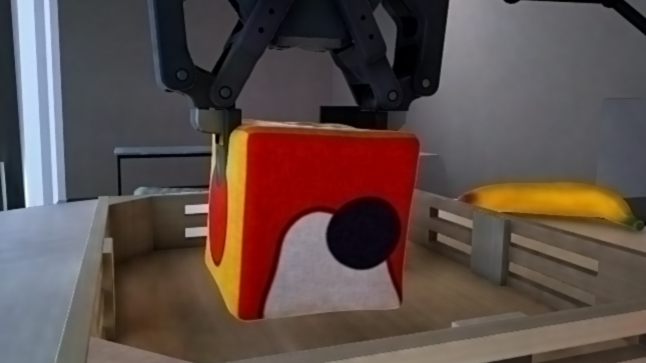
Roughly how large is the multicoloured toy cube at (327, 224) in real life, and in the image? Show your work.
Physical size ≈ 9.2 cm
Endpoints: (208, 217), (408, 229)
Size in the image = √((408 − 208)² + (229 − 217)²) = 200 px
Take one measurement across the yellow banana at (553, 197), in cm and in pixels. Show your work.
Physical size ≈ 3.8 cm
Endpoints: (551, 214), (555, 183)
Size in the image = √((555 − 551)² + (214 − 183)²) = 31 px
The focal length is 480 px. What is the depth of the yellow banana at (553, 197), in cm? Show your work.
Distance from the camera = focal length × physical size / size in the image = 480 × 3.8 / 31 = 58.8 cm
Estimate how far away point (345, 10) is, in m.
0.213
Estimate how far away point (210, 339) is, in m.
0.256
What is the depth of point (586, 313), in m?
0.178
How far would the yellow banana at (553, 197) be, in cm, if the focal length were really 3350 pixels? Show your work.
Distance from the camera = focal length × physical size / size in the image = 3350 × 3.8 / 31 = 410.6 cm
